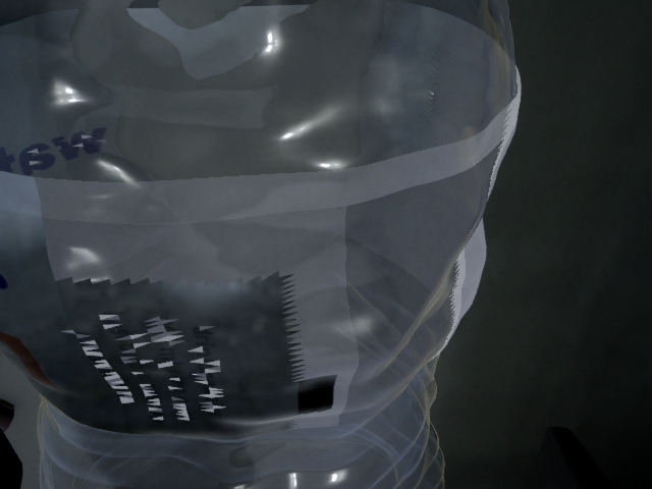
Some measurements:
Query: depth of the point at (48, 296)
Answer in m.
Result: 0.089 meters
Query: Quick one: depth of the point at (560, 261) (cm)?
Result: 16.1 centimeters
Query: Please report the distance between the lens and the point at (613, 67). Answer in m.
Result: 0.127 meters
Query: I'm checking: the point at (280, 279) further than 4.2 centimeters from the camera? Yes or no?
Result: yes
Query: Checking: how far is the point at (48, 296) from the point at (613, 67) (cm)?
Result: 10.2 centimeters
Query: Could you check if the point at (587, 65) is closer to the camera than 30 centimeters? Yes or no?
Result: yes
